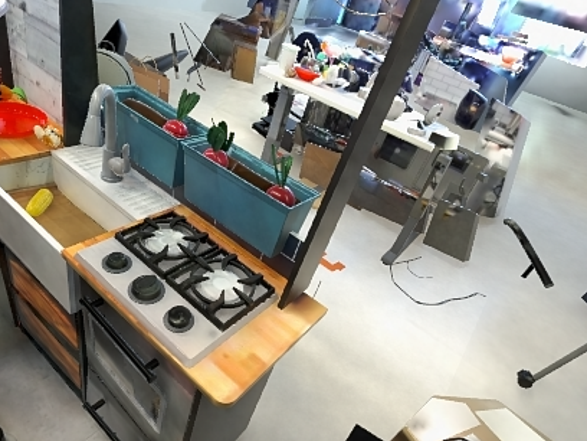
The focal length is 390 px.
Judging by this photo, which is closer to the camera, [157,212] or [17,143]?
[157,212]

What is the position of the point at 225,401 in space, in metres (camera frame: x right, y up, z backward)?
(-0.093, -0.248, -0.501)

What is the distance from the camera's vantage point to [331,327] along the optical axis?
1452 mm

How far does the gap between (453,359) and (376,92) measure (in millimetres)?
1333

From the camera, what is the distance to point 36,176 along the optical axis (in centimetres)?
87.2

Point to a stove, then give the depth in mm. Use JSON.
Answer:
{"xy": [194, 264], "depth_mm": 665}

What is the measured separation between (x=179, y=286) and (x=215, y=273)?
3.02 inches

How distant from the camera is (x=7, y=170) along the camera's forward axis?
81.0cm

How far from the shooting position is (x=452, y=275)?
1994mm

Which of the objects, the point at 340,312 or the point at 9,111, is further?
the point at 340,312

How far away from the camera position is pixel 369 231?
2132 millimetres

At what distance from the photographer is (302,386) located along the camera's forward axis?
1.20m

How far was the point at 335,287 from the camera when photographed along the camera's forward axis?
5.439 feet

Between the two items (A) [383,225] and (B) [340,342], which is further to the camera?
(A) [383,225]

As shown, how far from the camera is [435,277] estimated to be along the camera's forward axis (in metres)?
1.94

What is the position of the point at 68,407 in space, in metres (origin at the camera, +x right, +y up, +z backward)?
(-0.594, -0.494, -0.930)

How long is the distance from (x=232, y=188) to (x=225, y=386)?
337 mm

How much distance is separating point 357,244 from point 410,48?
5.099 feet
